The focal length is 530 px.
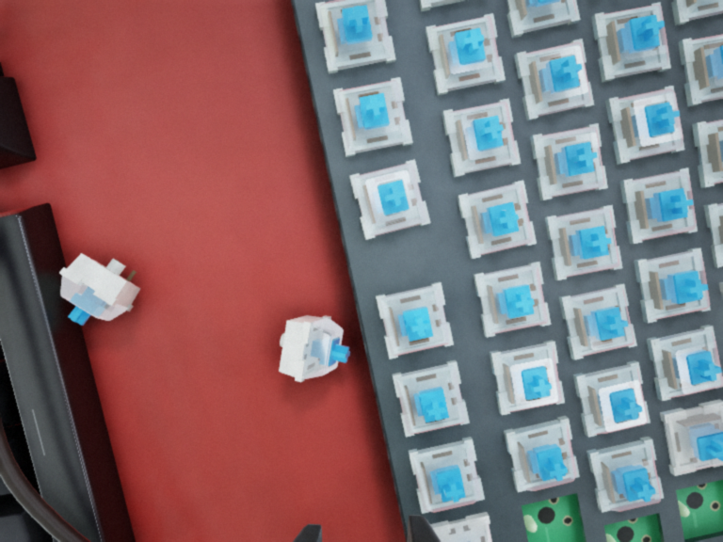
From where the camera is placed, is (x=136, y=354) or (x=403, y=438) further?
(x=136, y=354)

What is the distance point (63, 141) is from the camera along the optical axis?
0.469ft

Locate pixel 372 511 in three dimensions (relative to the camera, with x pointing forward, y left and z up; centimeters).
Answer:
(14.9, -0.3, -6.8)

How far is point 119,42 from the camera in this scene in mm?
141

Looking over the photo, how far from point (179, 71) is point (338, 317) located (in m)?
0.079

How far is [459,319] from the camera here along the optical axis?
12.5 centimetres

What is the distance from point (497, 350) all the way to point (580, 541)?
0.184 feet

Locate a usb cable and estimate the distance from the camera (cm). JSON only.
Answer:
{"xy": [17, 485], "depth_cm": 12.7}

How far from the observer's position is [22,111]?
14.1cm

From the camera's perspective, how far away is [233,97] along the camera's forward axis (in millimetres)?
142

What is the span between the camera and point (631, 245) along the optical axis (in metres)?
0.125

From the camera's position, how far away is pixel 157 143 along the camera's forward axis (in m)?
0.143

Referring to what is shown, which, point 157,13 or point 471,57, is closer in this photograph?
point 471,57

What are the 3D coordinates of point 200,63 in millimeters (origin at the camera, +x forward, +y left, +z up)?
(141, 43, 56)

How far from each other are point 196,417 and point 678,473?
4.90 inches

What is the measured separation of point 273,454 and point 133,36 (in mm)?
120

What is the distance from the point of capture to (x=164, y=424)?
148 mm

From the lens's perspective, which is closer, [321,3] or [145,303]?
[321,3]
